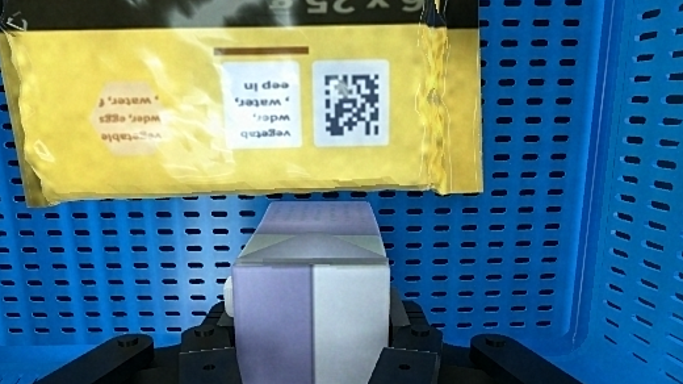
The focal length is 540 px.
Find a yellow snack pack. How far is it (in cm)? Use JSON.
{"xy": [180, 90], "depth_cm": 16.1}
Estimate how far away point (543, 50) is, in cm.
21.7
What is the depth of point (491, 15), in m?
0.214
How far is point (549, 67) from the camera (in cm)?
21.9
